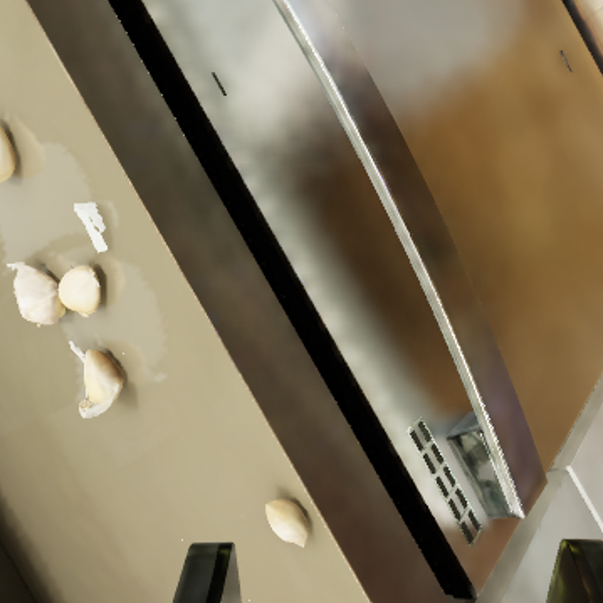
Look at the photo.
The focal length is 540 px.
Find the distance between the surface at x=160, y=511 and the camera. 34.2 cm
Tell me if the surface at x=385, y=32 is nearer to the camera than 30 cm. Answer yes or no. No
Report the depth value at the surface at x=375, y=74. 39.6 cm
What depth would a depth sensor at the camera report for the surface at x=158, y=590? 39.5 cm
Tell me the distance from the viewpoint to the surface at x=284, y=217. 29.2 cm
